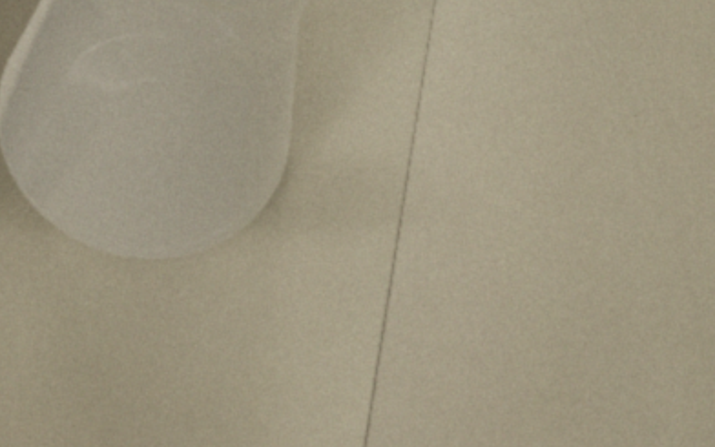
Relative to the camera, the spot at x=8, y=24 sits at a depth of 19.3 centimetres.
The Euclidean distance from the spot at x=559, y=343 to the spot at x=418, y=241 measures 6.3 centimetres.
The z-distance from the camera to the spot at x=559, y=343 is 24.4 centimetres.
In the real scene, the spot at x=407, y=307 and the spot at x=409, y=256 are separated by 1.8 centimetres, point to point.
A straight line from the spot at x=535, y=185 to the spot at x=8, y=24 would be 19.2 centimetres long.
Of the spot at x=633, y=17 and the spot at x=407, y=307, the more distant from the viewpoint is the spot at x=633, y=17.
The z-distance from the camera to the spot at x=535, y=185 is 25.7 centimetres.
